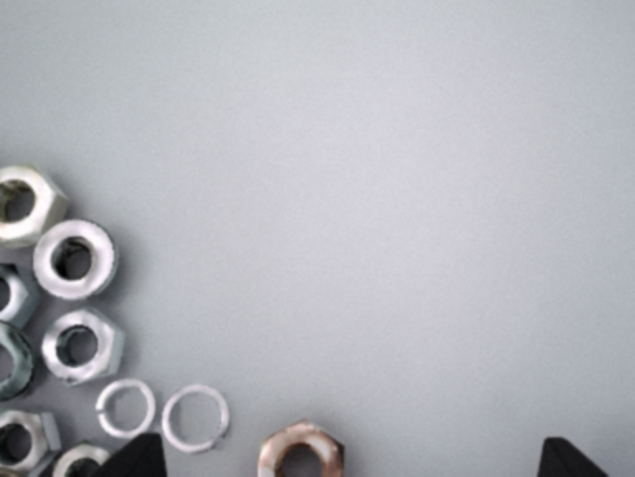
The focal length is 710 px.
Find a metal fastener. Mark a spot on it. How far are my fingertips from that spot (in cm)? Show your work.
Where the fingertips would meet: pixel (353, 466), depth ≈ 10.8 cm
Metal fastener: pixel (45, 255), depth ≈ 13.8 cm
Ahead = object depth - fingertip depth = 13.8 - 10.8 = 3.0 cm
Right of the fingertips ≈ -6.1 cm
Down from the fingertips ≈ -3.1 cm
Straight-line distance = sqrt(ahead^2 + right^2 + down^2) = sqrt(3.0^2 + (-6.1)^2 + (-3.1)^2) = 7.5 cm
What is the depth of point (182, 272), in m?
0.147
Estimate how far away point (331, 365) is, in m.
0.144
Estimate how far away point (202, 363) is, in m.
0.143
